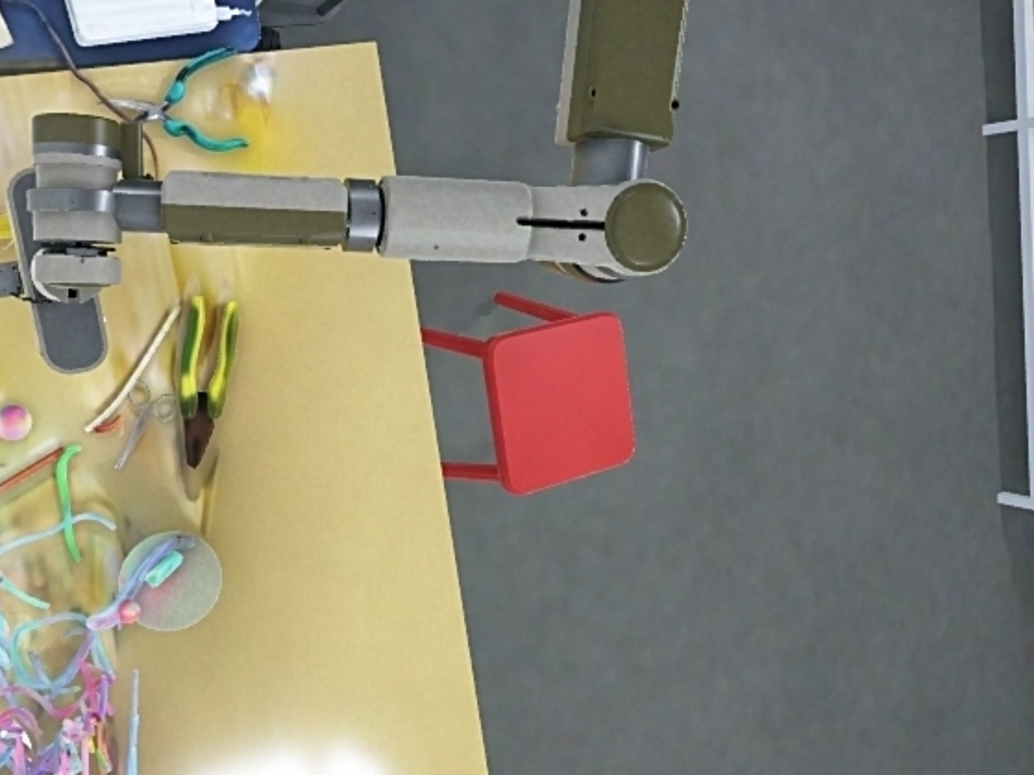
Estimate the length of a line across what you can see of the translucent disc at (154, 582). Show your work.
Actual size ≈ 9.9 cm
Edges: (154, 535), (154, 628)
Apparent size = 628 − 535 = 93 px
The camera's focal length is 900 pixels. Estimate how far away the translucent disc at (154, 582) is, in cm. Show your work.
Depth = focal length × actual size / apparent size = 900 × 9.9 / 93 = 95.8 cm
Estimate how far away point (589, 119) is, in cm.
64.0
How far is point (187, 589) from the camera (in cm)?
95.3
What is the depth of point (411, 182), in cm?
57.1
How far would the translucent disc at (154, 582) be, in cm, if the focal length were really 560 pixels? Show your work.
Depth = focal length × actual size / apparent size = 560 × 9.9 / 93 = 59.6 cm
